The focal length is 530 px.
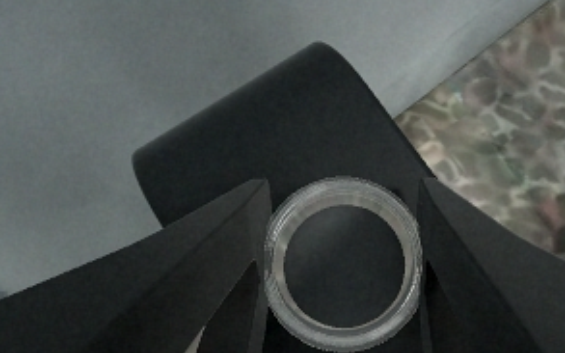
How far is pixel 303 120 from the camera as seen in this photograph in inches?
4.25

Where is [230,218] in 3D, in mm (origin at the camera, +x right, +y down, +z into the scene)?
(-6, 5, 68)

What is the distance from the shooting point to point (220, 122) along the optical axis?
0.11 meters

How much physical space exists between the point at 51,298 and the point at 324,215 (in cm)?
6.2

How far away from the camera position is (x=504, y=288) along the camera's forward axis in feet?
0.14

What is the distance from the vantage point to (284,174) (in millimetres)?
106

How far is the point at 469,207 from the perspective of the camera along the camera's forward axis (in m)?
0.07

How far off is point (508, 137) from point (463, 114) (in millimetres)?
38

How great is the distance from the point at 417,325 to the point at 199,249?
54 millimetres

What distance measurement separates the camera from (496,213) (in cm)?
37.2

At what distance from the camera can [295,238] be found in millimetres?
102

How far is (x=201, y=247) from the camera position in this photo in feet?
0.19

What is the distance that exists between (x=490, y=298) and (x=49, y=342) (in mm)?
34

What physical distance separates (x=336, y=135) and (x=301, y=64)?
2.0cm

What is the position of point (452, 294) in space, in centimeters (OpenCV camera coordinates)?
(2.0, 1.4, 5.9)

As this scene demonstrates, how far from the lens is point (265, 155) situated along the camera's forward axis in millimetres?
107

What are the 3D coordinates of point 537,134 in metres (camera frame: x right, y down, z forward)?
(0.196, -0.032, 0.381)
